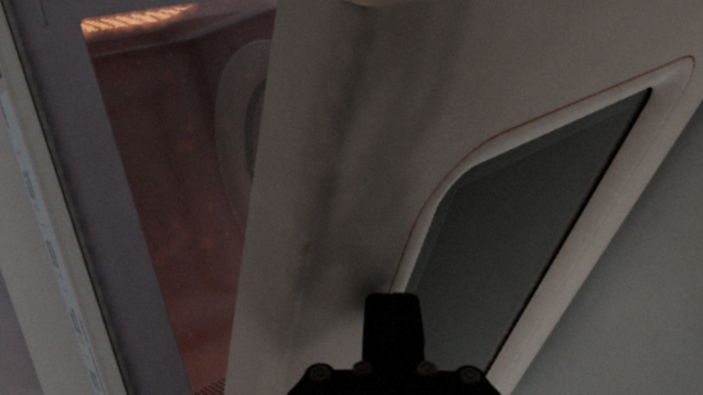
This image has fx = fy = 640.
Operator: is it lined up with the spot at (620, 148) within 5 cm or not
Robot: No
Operator: How far left or right should I steer the arm to line up with the spot at (95, 146), in cm? A rough figure will do.
Robot: 14 cm left
Operator: how far from the spot at (616, 392) are the gripper tips right now
In cm, please. A rough figure will do.
Robot: Approximately 29 cm
Operator: In the direction the gripper is pointing, how far off is the spot at (620, 148), in cm? A rough figure will do.
Robot: Approximately 11 cm
